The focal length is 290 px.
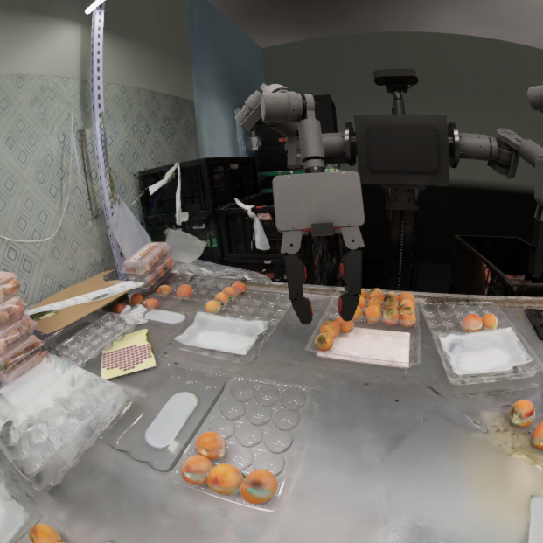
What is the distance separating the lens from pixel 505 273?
1.160 metres

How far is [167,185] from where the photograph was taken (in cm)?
117.4

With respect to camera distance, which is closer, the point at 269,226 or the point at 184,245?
the point at 269,226

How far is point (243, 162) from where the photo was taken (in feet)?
4.766

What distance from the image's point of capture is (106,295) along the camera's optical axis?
2.553 feet

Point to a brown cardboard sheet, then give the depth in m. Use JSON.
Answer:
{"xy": [75, 302], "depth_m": 0.721}

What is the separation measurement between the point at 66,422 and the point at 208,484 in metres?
0.253

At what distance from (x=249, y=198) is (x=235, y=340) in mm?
967

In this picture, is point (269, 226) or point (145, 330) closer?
point (145, 330)

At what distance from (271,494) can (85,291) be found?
0.855m

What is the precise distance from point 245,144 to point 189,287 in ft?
3.755

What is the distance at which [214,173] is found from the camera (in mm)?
1165

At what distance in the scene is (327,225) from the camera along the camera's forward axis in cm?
51.6

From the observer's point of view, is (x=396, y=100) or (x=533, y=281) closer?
(x=396, y=100)

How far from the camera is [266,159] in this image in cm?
165.1

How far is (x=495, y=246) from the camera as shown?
113.4 cm

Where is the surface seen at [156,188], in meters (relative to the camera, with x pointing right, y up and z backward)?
(-0.448, 0.322, -1.013)

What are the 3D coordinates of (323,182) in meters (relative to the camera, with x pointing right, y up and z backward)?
(0.101, 0.175, -0.535)
